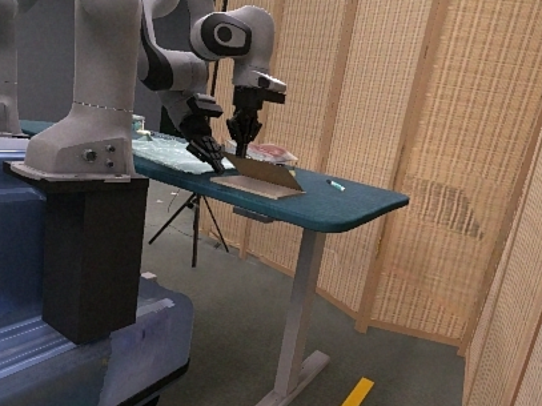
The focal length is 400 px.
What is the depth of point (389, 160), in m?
1.84
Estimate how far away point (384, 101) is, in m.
1.87
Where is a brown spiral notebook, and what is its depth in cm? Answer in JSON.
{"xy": [252, 177], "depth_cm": 117.8}
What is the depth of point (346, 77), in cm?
204.0
